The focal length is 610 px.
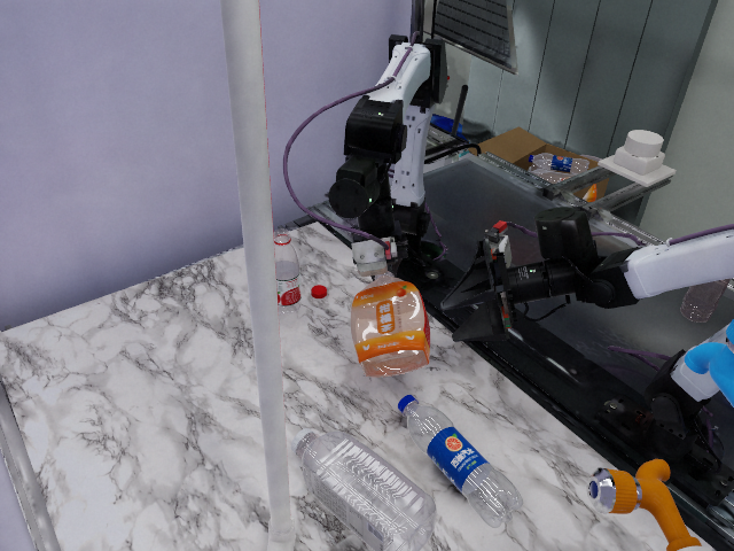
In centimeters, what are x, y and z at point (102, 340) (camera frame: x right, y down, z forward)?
(-47.5, 11.7, 109.7)

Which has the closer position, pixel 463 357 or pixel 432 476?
pixel 432 476

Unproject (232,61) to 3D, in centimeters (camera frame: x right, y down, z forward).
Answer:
(-9.0, -14.2, 40.6)

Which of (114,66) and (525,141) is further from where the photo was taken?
(525,141)

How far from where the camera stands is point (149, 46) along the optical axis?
1.069 m

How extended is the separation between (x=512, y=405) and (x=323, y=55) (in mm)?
816

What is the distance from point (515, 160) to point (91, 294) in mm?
1857

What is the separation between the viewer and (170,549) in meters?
0.792

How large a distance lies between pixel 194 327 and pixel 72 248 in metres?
0.286

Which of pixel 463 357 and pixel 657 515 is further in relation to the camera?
pixel 463 357

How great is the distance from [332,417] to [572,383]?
0.414 m

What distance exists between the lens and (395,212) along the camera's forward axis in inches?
46.84

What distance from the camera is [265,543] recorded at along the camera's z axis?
0.802m

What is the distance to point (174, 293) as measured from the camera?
47.60 inches

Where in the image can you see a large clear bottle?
[379, 502]

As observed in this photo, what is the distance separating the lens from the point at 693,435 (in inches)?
34.00

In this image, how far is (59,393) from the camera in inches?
39.23

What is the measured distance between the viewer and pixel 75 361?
1.055 metres
